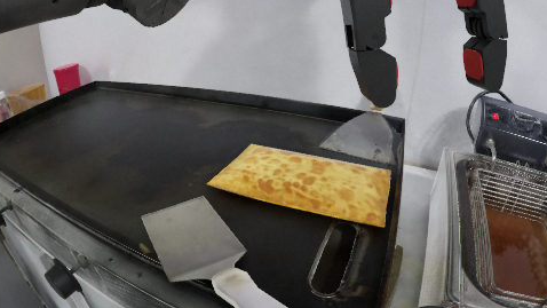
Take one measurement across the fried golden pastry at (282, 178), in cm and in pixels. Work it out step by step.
Actual size ≈ 20.2 cm
Edge pixels: (226, 167), (387, 199)
Size in the image = √((387 − 226)² + (199 − 167)²) = 164 px
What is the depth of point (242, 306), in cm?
17.9
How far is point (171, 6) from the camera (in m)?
0.289
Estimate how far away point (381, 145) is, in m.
0.448
